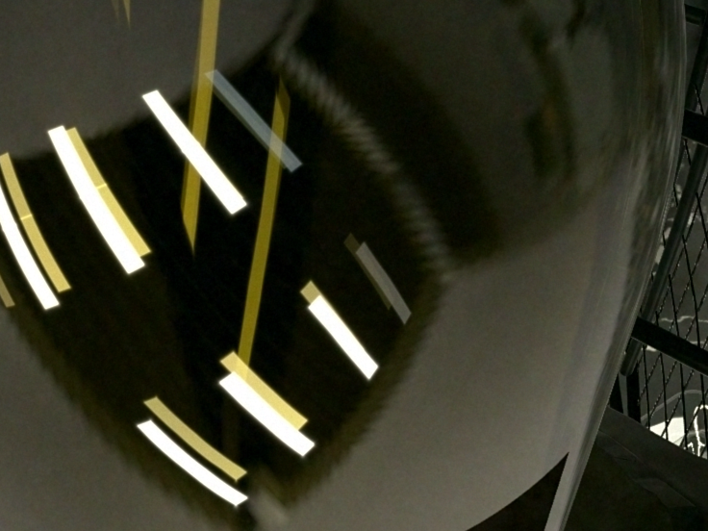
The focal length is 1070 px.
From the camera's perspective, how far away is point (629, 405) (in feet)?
0.993

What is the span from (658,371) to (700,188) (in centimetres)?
8.0

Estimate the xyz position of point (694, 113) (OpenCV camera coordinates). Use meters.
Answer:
(0.045, -0.020, 0.144)

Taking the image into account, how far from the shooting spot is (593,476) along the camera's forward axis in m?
0.114

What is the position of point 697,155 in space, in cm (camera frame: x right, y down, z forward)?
(8.0, -2.6, 25.2)

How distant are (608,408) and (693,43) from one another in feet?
0.529

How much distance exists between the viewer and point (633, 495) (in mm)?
103

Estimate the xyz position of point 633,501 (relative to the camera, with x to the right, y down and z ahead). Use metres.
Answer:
(0.027, 0.023, 0.103)

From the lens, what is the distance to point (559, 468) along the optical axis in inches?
3.29

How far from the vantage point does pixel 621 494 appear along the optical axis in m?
0.106

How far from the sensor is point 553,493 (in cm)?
8.7

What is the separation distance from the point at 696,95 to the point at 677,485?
0.599ft

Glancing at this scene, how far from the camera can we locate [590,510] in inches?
4.59

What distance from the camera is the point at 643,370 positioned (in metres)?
0.353

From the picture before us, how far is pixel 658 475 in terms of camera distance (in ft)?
0.340
